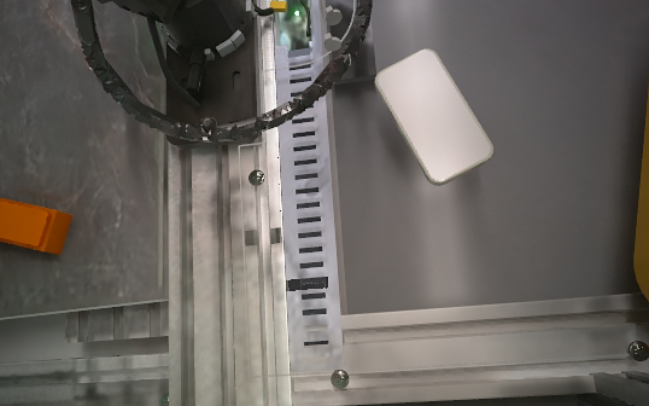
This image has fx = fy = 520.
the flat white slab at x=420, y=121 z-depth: 0.370 m
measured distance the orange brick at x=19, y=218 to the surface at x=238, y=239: 0.163 m
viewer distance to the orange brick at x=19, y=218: 0.386 m
